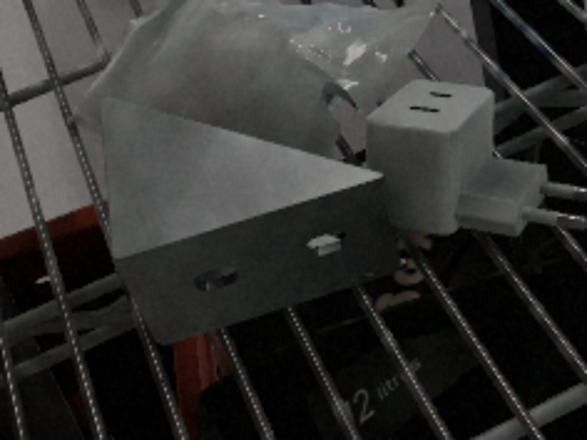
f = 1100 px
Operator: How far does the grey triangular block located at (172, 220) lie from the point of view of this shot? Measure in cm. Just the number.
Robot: 30.1
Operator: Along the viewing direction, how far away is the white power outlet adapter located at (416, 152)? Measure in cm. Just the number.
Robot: 30.0
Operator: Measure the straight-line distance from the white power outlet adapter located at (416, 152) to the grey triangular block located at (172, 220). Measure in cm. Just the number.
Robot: 6.9
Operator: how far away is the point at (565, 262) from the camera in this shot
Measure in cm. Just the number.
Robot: 41.1
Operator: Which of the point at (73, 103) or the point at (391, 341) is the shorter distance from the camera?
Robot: point at (391, 341)
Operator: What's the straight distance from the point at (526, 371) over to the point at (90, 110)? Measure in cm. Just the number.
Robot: 20.9
